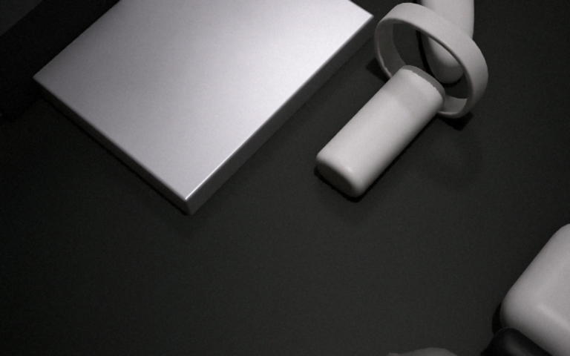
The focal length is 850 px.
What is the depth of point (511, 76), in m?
0.653
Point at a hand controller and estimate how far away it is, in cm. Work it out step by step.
Location: (416, 107)
Edge pixels: (364, 191), (449, 20)
Size in the image = √((449 - 364)² + (191 - 20)²) = 191 px
Real size ≈ 13.1 cm
Depth = focal length · real size / size in the image = 850 · 13.1 / 191 = 58.3 cm
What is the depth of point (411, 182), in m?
0.614
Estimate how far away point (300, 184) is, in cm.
61.8
